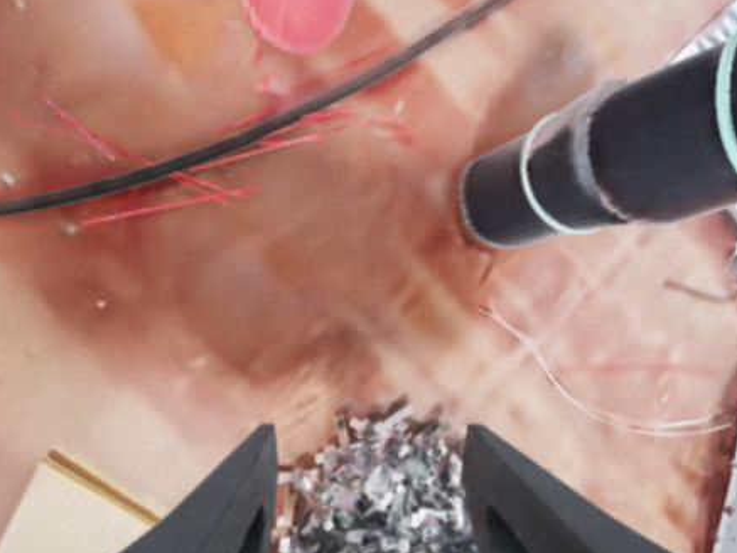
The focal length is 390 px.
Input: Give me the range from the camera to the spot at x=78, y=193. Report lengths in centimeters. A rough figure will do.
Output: Roughly 12 cm
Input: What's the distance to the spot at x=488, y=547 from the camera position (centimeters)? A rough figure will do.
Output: Roughly 7 cm
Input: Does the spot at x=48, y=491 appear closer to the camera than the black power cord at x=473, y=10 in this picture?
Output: Yes
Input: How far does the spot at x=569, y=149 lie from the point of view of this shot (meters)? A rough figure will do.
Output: Roughly 0.11 m
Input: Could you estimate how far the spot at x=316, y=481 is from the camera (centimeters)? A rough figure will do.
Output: Roughly 14 cm
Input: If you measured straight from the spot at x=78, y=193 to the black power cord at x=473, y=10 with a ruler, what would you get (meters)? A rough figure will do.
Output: Roughly 0.17 m
